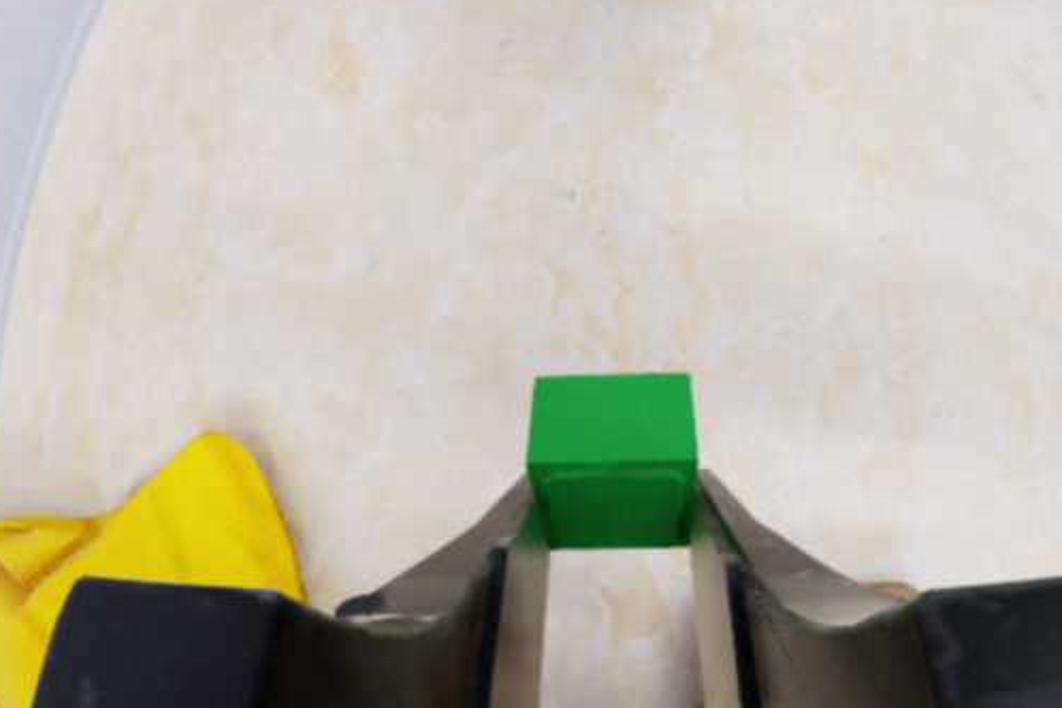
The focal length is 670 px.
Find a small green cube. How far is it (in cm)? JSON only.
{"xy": [593, 448], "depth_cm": 12.3}
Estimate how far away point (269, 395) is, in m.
0.30
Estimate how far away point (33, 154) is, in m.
0.32
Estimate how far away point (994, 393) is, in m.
0.28
